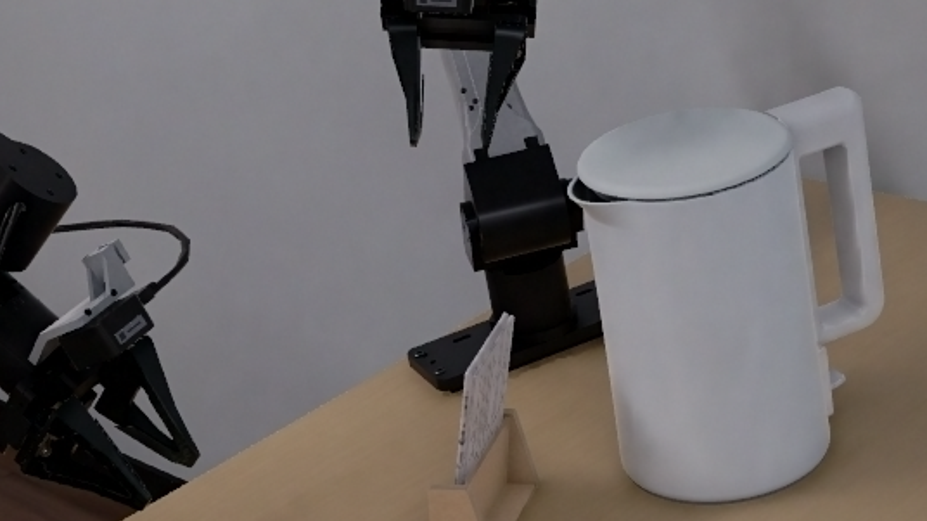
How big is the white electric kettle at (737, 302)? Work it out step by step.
Actual size ≈ 25.6 cm
Opposite edges: (708, 107), (766, 496)
Apparent size = √((766 - 708)² + (496 - 107)²) = 393 px
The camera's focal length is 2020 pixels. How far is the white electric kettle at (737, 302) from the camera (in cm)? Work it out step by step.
Distance from the camera = focal length × actual size / apparent size = 2020 × 25.6 / 393 = 131.6 cm
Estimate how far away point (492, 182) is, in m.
1.499
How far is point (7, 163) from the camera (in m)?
1.210
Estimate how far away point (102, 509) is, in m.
3.055
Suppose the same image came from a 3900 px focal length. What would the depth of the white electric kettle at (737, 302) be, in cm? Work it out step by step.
Distance from the camera = focal length × actual size / apparent size = 3900 × 25.6 / 393 = 254.0 cm
